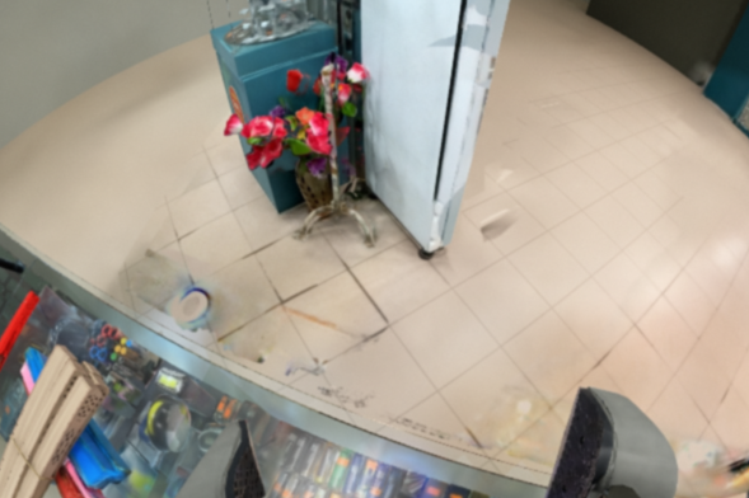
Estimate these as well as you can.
Looking at this wrist-camera photo, should the end effector go up or down to be pointed right at the surface at x=112, y=480?
Answer:
Down.
The gripper must shift which way to line up with the surface at x=85, y=452, left or right?
Answer:
Left.
Looking down the gripper's axis, how far ahead of the tips is the surface at x=85, y=452? I need it in cm.
Answer:
Approximately 9.1cm.
Depth to the surface at x=112, y=480, please. I need it in cm.
Answer:
Approximately 27.4cm.
I need to line up with the surface at x=112, y=480. How far sideways? I need it in cm.
Answer:
Left by 30.4cm.
